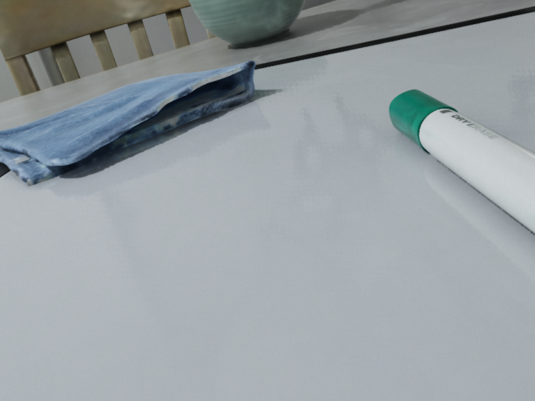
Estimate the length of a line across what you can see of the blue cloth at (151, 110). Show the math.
Real size ≈ 17.4 cm
Opposite edges: (0, 161), (252, 77)
Size in the image = √((252 − 0)² + (161 − 77)²) = 266 px
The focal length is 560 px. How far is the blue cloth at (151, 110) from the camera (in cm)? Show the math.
Distance = focal length × real size ÷ size in the image = 560 × 17.4 ÷ 266 = 36.6 cm
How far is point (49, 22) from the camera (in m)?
0.878
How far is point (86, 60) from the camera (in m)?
2.155
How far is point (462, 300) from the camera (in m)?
0.140
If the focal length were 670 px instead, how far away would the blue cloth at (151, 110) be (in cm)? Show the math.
Distance = focal length × real size ÷ size in the image = 670 × 17.4 ÷ 266 = 43.8 cm
